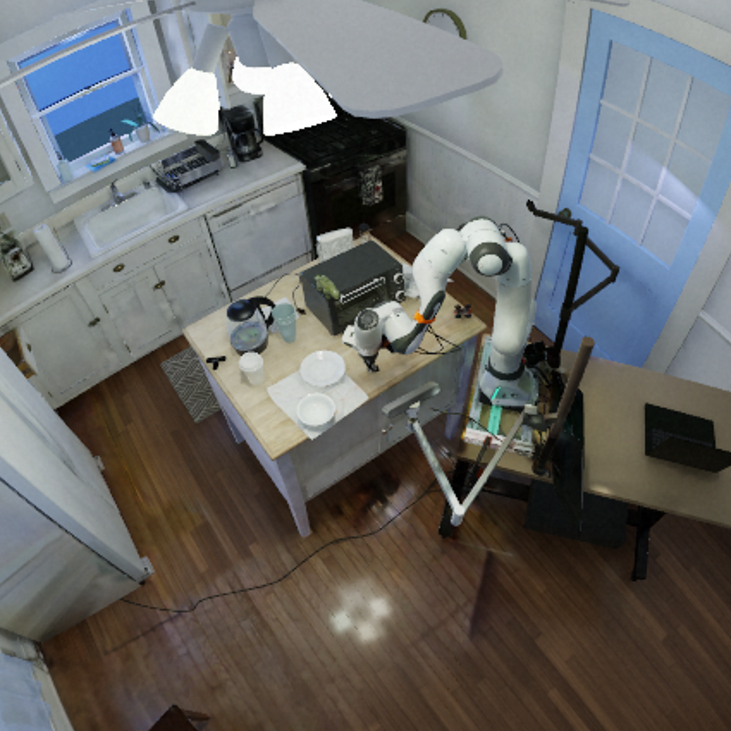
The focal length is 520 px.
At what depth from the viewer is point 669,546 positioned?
7.754ft

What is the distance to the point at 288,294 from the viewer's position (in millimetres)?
2291

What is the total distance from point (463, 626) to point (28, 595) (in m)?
1.989

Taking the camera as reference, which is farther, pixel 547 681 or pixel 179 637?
pixel 179 637

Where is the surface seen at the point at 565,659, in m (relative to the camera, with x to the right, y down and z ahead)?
(0.969, 1.331, 2.050)

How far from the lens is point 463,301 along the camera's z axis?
3.492 meters

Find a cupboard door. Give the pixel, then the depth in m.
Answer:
(62, 320), 2.653 m

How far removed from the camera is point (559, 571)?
2327 millimetres

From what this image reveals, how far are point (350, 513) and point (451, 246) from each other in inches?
63.05

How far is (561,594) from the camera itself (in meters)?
2.254

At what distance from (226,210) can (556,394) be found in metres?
2.079

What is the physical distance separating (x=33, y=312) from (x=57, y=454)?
1.039 m

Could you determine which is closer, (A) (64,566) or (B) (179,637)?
(A) (64,566)

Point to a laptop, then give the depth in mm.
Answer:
(678, 444), 1588 mm

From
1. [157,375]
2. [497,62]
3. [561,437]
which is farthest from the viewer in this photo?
[157,375]

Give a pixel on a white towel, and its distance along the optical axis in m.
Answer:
(286, 401), 1.912 m

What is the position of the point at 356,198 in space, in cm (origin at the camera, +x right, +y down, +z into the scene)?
(-4.2, -111.2, 337.5)

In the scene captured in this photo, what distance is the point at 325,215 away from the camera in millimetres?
3313

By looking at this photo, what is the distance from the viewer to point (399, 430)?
2.348m

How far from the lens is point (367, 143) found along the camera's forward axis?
123.88 inches
